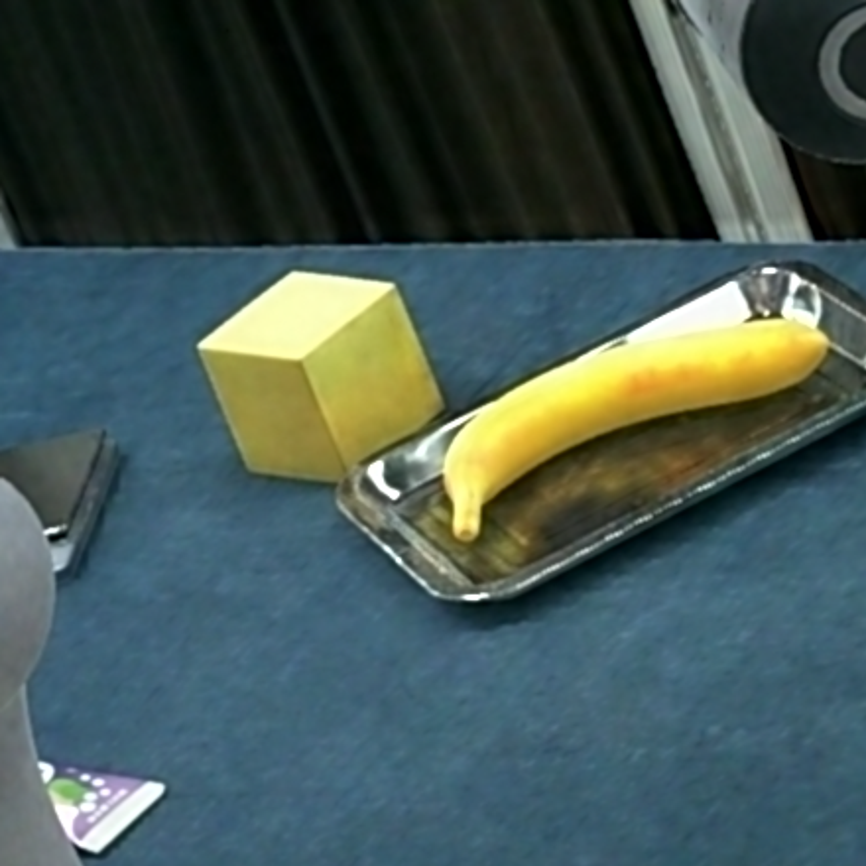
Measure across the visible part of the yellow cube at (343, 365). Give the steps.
Actual size ~ 9.7 cm
Edge pixels: (225, 415), (415, 336)
Size in the image = sqrt((415 - 225)**2 + (415 - 336)**2) = 206 px
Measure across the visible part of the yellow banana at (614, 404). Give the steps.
Actual size ~ 17.6 cm
Edge pixels: (444, 487), (793, 318)
Size in the image = sqrt((793 - 444)**2 + (487 - 318)**2) = 388 px
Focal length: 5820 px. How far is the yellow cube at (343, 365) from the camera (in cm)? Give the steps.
Depth = focal length * actual size / size in the image = 5820 * 9.7 / 206 = 274.0 cm
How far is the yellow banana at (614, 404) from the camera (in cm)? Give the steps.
Depth = focal length * actual size / size in the image = 5820 * 17.6 / 388 = 264.0 cm
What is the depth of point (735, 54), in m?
2.081
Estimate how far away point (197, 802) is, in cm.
250.6
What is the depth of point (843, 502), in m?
2.572
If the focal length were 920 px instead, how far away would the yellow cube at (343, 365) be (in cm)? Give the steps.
Depth = focal length * actual size / size in the image = 920 * 9.7 / 206 = 43.3 cm
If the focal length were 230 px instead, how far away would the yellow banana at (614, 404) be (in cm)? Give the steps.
Depth = focal length * actual size / size in the image = 230 * 17.6 / 388 = 10.4 cm
